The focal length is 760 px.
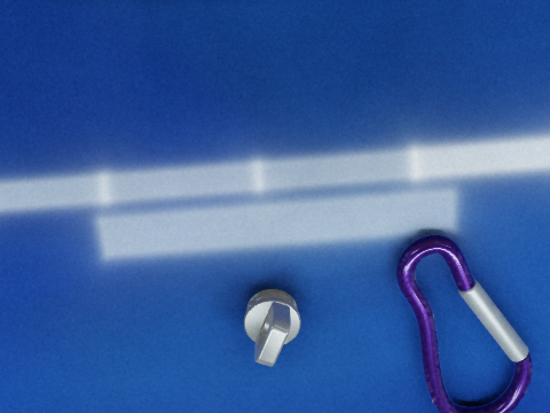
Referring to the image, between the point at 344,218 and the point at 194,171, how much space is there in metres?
0.030

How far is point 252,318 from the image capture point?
147 millimetres

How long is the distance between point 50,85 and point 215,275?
48 mm

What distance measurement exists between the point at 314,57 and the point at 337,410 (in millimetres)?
78

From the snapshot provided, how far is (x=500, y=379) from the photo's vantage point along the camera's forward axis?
0.528ft

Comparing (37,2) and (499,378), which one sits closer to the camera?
(37,2)

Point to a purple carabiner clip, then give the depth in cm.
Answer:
[461, 274], 14.5 cm

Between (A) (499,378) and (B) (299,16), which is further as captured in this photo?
(A) (499,378)

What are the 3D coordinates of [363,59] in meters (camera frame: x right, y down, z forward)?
(0.015, -0.025, 0.130)

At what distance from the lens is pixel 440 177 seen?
140mm

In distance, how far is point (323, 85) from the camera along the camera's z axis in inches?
5.21

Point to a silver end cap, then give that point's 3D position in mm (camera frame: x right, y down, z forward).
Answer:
[276,313], at (0, 20, 142)

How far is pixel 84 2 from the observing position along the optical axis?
0.412ft

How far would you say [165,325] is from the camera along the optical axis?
154 mm

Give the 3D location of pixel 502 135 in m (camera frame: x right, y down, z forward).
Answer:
(0.041, -0.013, 0.137)

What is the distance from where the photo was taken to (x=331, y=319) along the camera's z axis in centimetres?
15.4

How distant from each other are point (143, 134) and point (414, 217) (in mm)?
53

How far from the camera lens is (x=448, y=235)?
0.146 m

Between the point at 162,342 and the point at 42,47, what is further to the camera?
the point at 162,342
